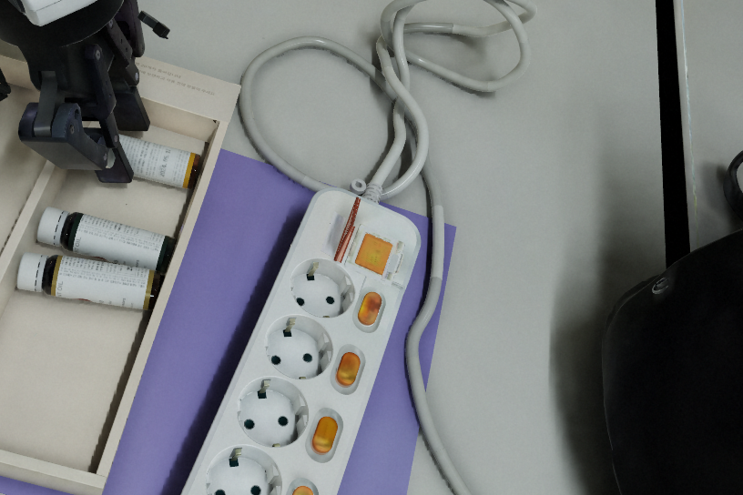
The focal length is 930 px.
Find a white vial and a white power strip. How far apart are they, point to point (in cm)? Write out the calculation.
White vial: pixel (157, 159), depth ≈ 58.5 cm
White power strip: pixel (347, 288), depth ≈ 56.1 cm
Offset across the image ≈ 14.4 cm
Depth offset = 58.5 − 56.1 = 2.4 cm
Straight-line distance = √(offset across the image² + depth offset²) = √(14.4² + 2.4²) = 14.6 cm
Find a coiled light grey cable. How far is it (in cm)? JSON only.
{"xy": [398, 92], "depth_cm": 66.6}
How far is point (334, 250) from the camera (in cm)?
56.3
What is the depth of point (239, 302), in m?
0.573
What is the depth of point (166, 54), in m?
0.672
